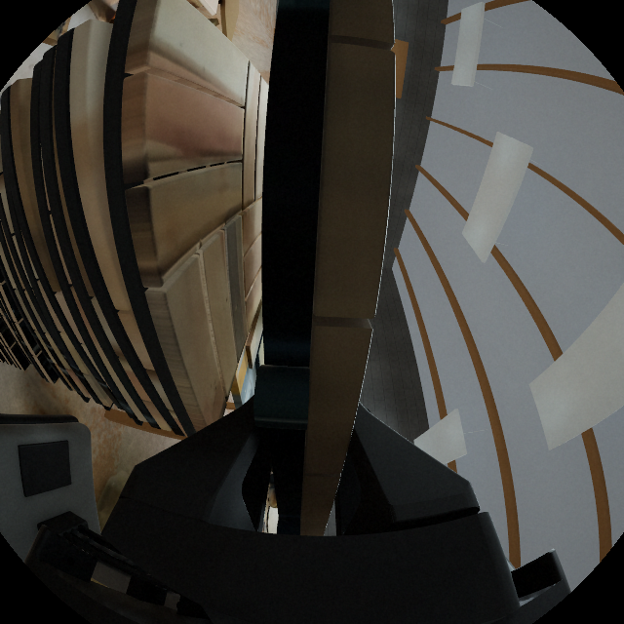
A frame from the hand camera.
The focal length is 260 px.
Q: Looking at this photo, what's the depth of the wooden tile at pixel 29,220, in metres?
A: 0.085
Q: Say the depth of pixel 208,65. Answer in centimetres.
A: 9.4
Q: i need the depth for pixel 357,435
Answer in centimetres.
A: 6.1
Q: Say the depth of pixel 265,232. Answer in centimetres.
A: 4.1
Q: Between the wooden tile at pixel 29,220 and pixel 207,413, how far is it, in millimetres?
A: 182
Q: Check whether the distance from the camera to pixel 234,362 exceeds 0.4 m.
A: No.
